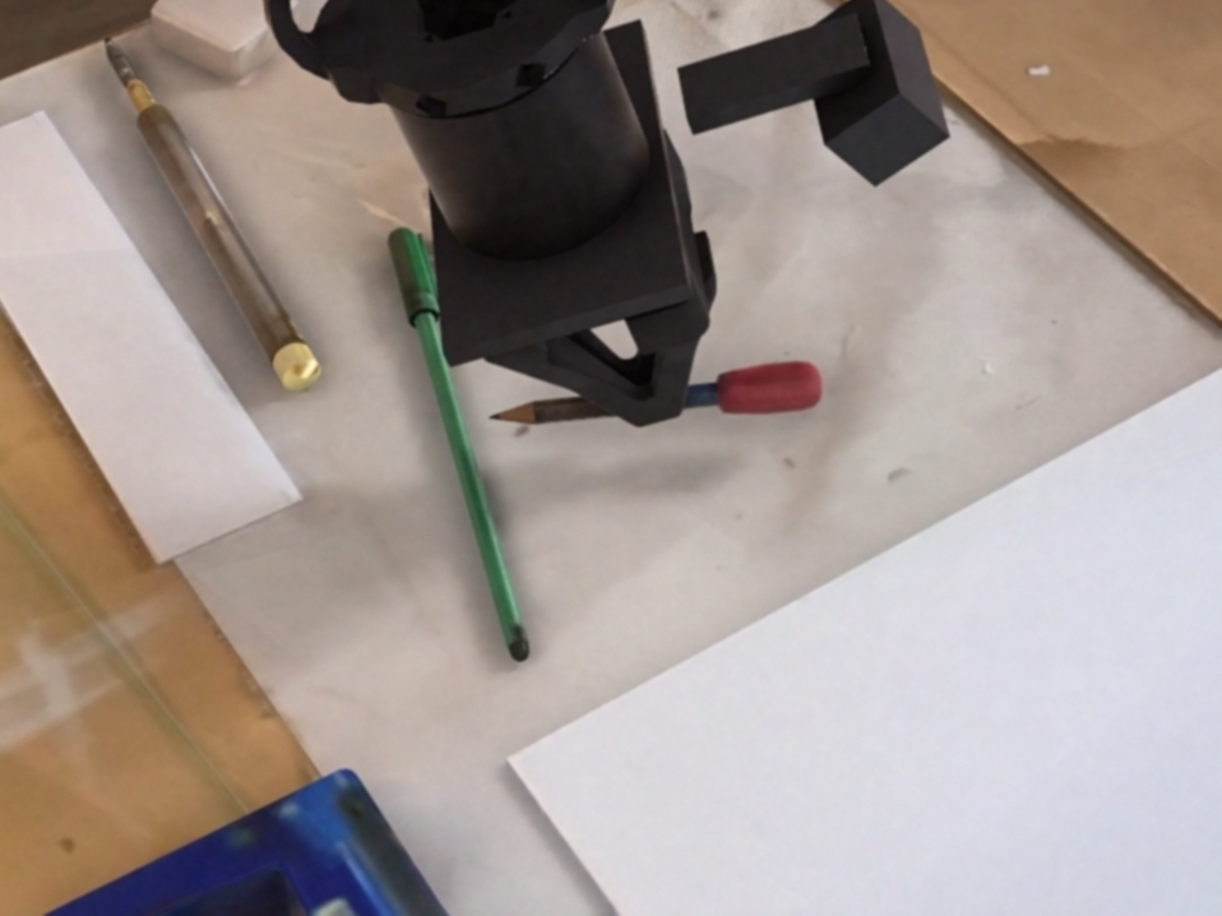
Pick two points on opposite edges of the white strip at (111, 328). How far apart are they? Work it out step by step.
True span ≈ 4.7 cm
Edge pixels: (41, 371), (167, 295)
Apparent span = √((167 - 41)² + (371 - 295)²) = 147 px
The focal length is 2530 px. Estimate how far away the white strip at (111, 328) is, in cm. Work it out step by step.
Distance from the camera = focal length × true span / apparent span = 2530 × 4.7 / 147 = 80.9 cm
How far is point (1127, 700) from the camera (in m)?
0.691
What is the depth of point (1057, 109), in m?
0.850
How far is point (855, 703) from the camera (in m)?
0.691
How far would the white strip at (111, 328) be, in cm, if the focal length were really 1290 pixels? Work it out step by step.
Distance from the camera = focal length × true span / apparent span = 1290 × 4.7 / 147 = 41.2 cm
